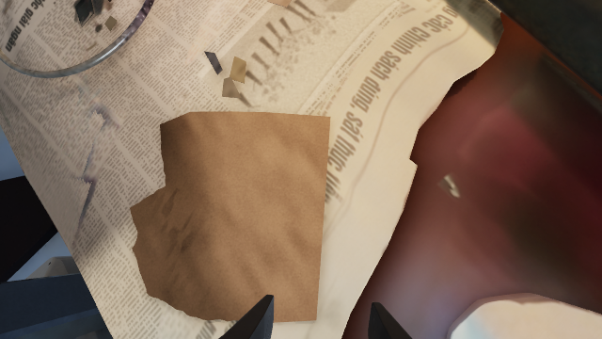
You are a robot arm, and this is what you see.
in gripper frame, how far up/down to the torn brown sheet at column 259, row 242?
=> It's 1.2 in down.
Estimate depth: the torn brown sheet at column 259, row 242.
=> Roughly 8.1 in from the viewpoint.
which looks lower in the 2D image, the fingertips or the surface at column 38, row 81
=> The fingertips are lower in the 2D image.
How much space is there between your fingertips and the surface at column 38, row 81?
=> Approximately 15.1 in.
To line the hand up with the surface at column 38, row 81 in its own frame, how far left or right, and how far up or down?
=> Go 12.5 in left and 3.5 in up.
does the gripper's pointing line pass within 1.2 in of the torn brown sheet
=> no
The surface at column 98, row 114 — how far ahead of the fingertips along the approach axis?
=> Close to 6.4 in.
